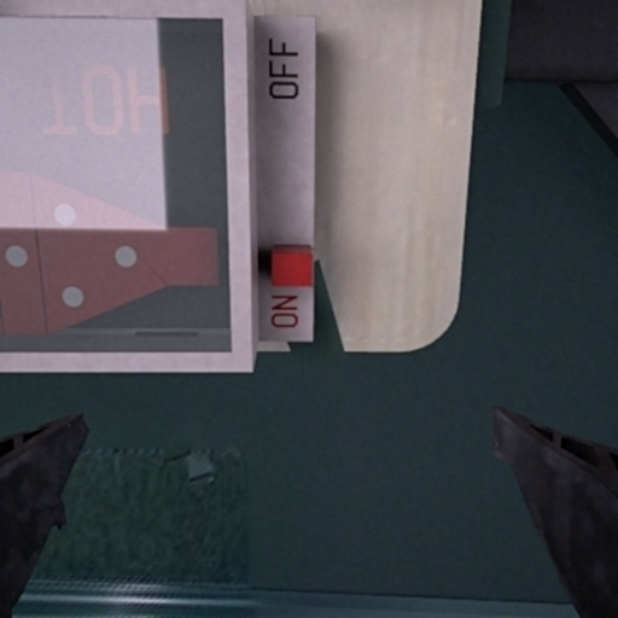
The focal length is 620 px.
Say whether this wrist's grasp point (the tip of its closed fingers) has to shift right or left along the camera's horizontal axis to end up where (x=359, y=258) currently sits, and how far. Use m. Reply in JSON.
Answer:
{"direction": "right", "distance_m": 0.024}

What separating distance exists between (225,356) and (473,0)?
16.2cm

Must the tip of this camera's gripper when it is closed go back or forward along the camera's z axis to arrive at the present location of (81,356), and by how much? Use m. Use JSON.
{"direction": "forward", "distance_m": 0.082}

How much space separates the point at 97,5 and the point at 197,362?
111 millimetres

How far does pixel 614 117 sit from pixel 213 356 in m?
0.634

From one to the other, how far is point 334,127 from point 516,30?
478 millimetres

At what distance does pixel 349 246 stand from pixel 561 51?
504mm

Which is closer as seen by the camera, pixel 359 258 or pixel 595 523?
pixel 595 523

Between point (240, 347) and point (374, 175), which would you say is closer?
point (240, 347)

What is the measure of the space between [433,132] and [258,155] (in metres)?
0.073

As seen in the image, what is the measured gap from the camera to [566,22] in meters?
0.623

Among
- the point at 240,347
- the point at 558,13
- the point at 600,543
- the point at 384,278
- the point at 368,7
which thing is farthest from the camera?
the point at 558,13

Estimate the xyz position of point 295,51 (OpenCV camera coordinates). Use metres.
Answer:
(-0.005, -0.088, 0.212)

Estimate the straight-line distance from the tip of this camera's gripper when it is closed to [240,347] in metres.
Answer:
0.086

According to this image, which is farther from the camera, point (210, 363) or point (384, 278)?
point (384, 278)

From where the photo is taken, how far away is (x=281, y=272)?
0.214m

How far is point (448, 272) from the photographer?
26.0 centimetres

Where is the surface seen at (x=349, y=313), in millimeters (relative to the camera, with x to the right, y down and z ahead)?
(17, 2, 264)

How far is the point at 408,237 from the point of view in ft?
0.841

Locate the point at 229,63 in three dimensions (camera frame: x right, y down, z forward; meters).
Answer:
(-0.023, -0.072, 0.182)

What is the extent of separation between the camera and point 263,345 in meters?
0.268

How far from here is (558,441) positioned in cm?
9.9

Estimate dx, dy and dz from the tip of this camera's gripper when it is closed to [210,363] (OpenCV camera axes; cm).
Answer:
(-2.9, -0.9, 8.4)

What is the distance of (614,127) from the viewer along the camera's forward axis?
0.676 m

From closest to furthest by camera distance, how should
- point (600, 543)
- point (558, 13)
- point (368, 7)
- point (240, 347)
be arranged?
point (600, 543), point (240, 347), point (368, 7), point (558, 13)

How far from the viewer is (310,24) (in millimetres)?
210

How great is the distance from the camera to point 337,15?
0.233m
